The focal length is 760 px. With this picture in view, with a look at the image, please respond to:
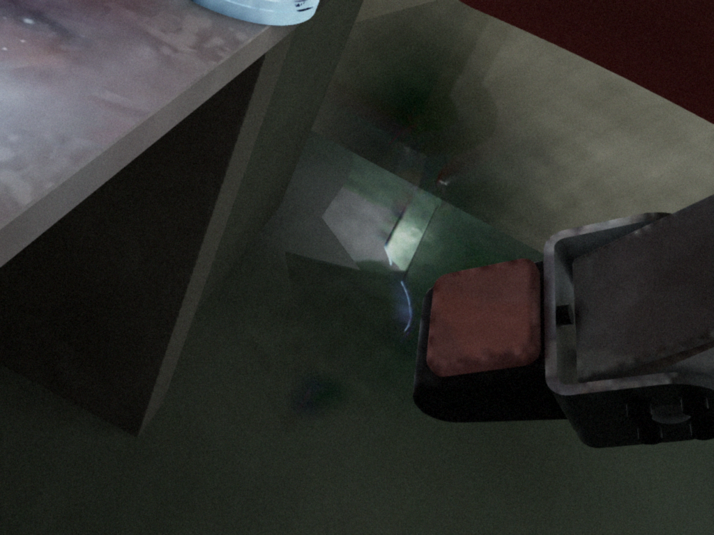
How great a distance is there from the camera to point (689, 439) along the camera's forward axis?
128mm

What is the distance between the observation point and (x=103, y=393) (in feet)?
4.239

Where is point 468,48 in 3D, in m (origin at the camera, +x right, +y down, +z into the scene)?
(0.294, -0.576, 2.003)

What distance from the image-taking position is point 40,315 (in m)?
1.229

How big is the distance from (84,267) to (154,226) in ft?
0.536

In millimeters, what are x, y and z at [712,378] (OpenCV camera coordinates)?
(56, 18, 120)

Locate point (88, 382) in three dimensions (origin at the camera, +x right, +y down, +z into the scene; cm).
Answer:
(-45.4, 19.4, 128.8)

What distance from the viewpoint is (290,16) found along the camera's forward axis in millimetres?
627

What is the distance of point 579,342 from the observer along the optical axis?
13.1cm

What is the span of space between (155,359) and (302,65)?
0.571 metres

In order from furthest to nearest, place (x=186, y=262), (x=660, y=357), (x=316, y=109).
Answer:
(x=316, y=109) → (x=186, y=262) → (x=660, y=357)

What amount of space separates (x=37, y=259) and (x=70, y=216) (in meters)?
0.121

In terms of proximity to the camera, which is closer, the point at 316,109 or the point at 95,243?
the point at 95,243

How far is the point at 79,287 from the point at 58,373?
0.220m

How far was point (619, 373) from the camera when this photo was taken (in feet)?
0.404

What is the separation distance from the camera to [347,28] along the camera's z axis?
158.9 cm

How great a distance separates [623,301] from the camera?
0.129m

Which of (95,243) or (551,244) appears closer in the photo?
(551,244)

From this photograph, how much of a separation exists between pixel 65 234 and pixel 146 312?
0.534 feet

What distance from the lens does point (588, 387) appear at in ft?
0.399

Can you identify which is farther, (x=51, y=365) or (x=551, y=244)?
(x=51, y=365)

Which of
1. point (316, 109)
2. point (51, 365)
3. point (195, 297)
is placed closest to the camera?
point (195, 297)
